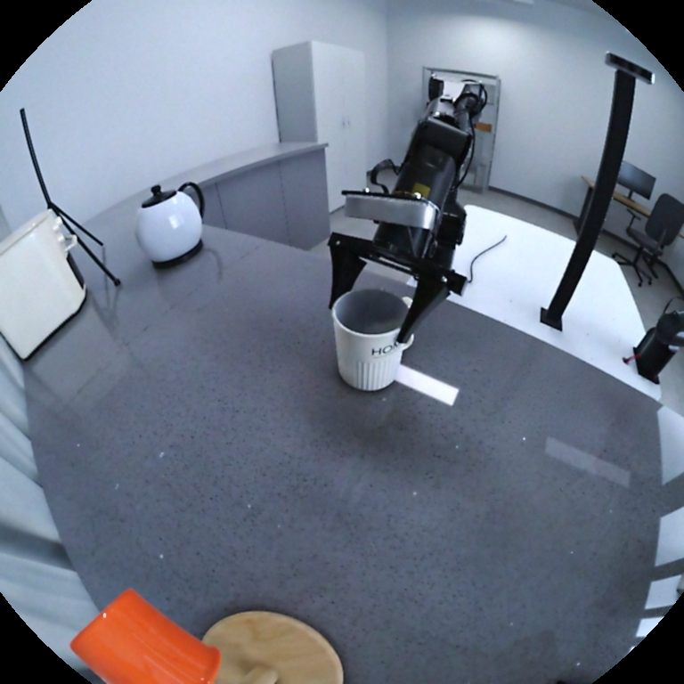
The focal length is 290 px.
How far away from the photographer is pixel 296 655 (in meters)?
0.140

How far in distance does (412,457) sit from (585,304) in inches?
26.51

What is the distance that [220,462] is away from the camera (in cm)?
28.6

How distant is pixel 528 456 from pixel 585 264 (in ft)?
1.320

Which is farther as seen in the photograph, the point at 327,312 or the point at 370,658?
the point at 327,312

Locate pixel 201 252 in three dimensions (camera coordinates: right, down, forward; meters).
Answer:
(-0.343, -0.219, 0.634)

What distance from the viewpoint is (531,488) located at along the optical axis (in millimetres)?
244

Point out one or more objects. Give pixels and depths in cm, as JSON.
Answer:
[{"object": "orange mug", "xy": [135, 598], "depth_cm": 8.7}, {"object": "kettle", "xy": [162, 222], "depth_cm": 51.3}, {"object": "white mug", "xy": [370, 353], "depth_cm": 29.4}]

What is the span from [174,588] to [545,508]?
39.4 centimetres

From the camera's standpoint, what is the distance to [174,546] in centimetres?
21.4

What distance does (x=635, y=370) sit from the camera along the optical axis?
41.9 centimetres

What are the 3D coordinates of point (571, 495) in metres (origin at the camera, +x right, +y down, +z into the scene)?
(0.261, 0.175, 0.226)

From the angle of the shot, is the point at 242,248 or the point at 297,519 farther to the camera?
the point at 242,248

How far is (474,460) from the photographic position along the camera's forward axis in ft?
0.907

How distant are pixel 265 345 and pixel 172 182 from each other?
1.709 m

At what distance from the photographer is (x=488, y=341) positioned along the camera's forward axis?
396 millimetres

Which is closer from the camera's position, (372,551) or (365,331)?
(372,551)

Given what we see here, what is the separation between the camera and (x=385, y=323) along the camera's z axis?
0.358 meters
